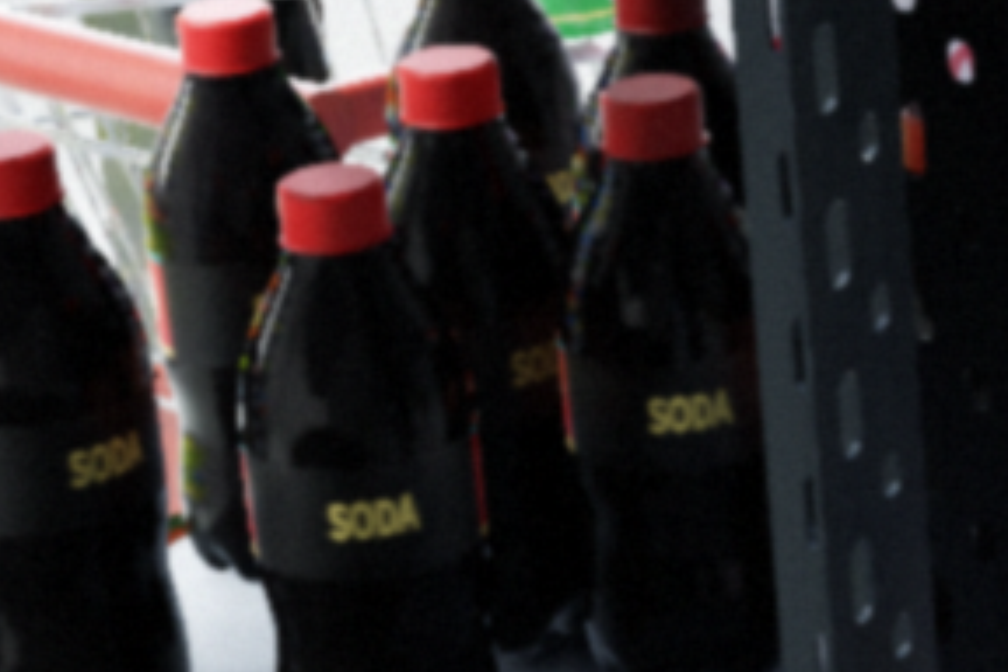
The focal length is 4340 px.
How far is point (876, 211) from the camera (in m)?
0.902
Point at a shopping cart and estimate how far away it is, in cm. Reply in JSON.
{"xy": [29, 50], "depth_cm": 152.2}
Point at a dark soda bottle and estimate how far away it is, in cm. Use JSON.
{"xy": [316, 407], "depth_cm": 108.3}
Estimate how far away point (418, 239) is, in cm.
117.0
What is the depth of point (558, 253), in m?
1.185
